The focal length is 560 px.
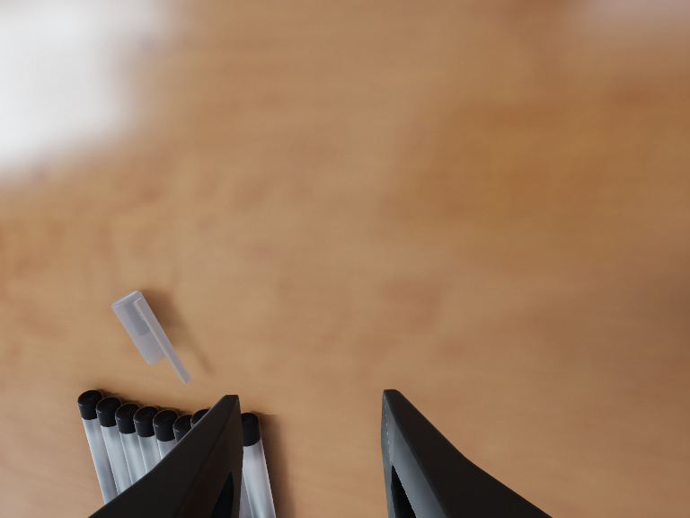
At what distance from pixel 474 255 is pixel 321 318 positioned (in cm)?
5.2

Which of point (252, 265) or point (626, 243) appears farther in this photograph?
point (252, 265)

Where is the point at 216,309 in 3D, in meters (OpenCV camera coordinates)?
(-0.042, 0.017, 0.185)

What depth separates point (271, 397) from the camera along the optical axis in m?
0.196

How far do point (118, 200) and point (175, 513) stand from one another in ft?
0.432

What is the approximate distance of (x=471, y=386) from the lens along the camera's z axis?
6.49 inches

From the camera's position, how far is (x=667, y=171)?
122mm

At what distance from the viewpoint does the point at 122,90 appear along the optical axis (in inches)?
6.26

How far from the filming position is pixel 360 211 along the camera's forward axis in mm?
151

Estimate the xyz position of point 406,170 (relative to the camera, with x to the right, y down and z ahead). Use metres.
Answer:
(0.015, -0.022, 0.142)

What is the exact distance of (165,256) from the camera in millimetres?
182

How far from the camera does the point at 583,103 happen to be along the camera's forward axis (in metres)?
0.121

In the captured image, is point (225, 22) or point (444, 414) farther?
point (444, 414)

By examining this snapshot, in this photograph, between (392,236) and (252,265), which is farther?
(252,265)

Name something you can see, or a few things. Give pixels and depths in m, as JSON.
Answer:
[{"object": "translucent pen cap", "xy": [136, 309], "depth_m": 0.186}]

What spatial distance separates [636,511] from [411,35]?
148 millimetres

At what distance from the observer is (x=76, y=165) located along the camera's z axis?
0.177 meters

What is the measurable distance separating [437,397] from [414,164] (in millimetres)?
74
